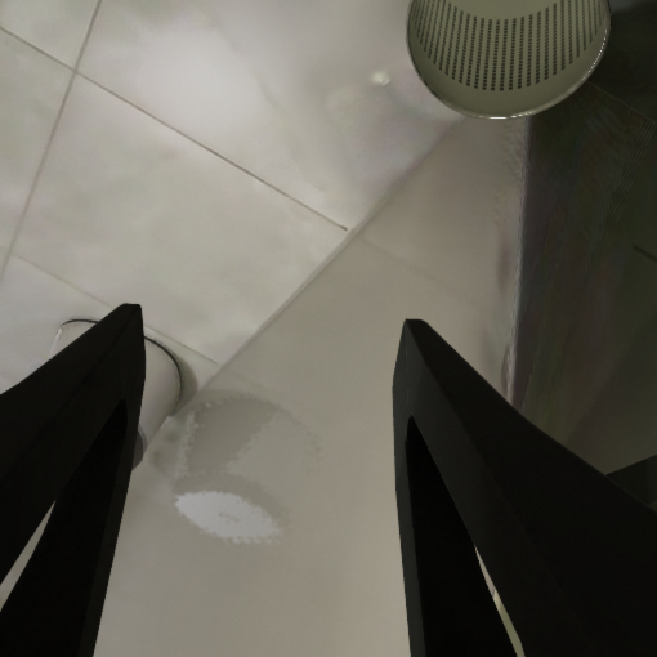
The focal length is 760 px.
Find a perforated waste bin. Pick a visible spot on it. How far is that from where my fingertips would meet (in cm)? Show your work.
Where the fingertips would meet: pixel (270, 341), depth: about 11.9 cm
Perforated waste bin: pixel (468, 13), depth: about 98.5 cm
Ahead = object depth - fingertip depth = 98.5 - 11.9 = 86.6 cm
Right of the fingertips: about 30.5 cm
Down from the fingertips: about -36.2 cm
Total distance = sqrt(ahead^2 + right^2 + down^2) = sqrt(86.6^2 + 30.5^2 + (-36.2)^2) = 98.7 cm
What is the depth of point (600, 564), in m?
0.057
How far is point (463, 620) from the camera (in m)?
0.094
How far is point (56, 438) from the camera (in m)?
0.078
